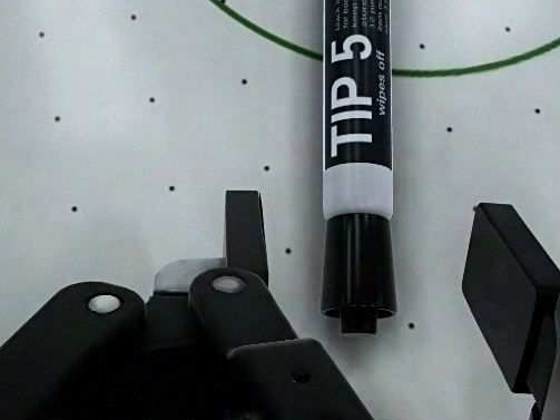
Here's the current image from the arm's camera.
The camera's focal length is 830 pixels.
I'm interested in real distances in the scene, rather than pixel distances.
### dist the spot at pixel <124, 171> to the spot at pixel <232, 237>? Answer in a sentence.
The distance separating the spot at pixel <124, 171> and the spot at pixel <232, 237> is roughly 7.6 cm.

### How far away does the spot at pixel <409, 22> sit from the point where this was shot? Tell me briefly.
The depth of the spot at pixel <409, 22> is 23.3 cm.

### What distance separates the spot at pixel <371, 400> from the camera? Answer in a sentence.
From the look of it, the spot at pixel <371, 400> is 20.3 cm from the camera.

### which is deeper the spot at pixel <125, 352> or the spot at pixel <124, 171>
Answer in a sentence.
Between the spot at pixel <125, 352> and the spot at pixel <124, 171>, the object deeper in the scene is the spot at pixel <124, 171>.

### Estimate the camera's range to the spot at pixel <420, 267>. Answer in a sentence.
The spot at pixel <420, 267> has a depth from the camera of 21.3 cm.

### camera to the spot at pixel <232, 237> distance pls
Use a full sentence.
The camera's distance to the spot at pixel <232, 237> comes out to 14.7 cm.

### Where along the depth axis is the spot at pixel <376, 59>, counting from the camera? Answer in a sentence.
In camera coordinates, the spot at pixel <376, 59> has a depth of 21.0 cm.

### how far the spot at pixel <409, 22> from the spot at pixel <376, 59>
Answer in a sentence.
The real-world distance between the spot at pixel <409, 22> and the spot at pixel <376, 59> is approximately 3.0 cm.

